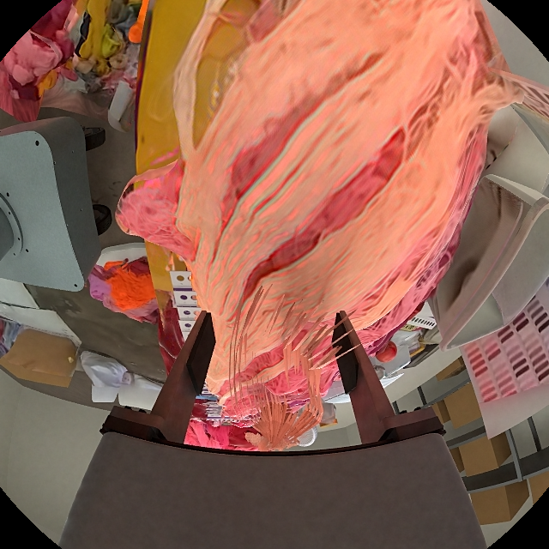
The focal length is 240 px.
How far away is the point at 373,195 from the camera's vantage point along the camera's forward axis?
5.44 inches

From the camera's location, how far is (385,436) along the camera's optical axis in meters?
0.08

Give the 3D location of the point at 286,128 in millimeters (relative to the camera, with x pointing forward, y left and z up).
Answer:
(129, -7, 90)

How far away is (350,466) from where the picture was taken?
0.200ft

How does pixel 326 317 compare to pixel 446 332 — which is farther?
pixel 446 332

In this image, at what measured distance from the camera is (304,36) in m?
0.10

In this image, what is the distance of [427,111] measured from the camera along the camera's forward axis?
10.5 centimetres

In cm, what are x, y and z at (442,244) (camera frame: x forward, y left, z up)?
(16.9, -14.3, 2.5)

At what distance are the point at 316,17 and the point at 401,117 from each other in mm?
87

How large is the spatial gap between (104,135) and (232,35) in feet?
2.18

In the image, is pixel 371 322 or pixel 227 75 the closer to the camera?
pixel 227 75

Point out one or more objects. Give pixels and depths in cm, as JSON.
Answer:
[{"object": "orange tuft", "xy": [131, 292], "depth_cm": 87.1}]

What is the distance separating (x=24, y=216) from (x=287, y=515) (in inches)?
29.83

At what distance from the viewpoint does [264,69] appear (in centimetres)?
12.2

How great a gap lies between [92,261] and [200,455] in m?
0.75

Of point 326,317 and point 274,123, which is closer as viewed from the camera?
point 274,123

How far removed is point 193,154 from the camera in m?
0.18

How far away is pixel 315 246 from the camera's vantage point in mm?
167
